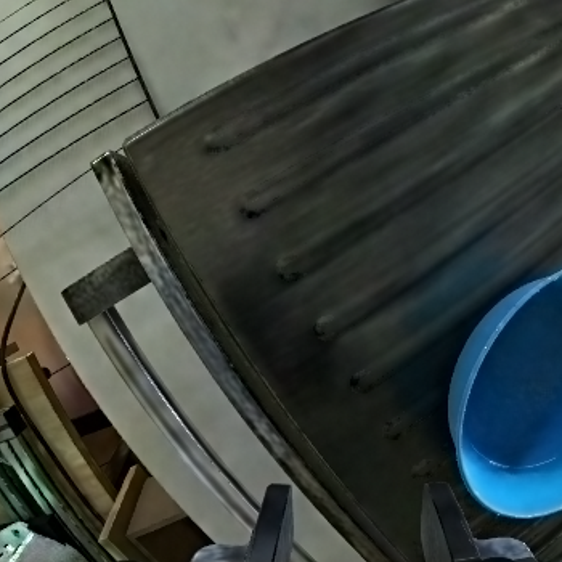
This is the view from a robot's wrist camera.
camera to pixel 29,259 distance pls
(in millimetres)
413 millimetres or so.
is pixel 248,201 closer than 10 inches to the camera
yes
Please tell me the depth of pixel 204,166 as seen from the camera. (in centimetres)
Pixel 204,166 sits about 16.5 centimetres away.
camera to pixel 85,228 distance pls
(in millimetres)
Estimated at 413 millimetres.
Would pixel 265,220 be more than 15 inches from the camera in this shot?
no
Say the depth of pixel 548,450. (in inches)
It's 7.3 inches away.
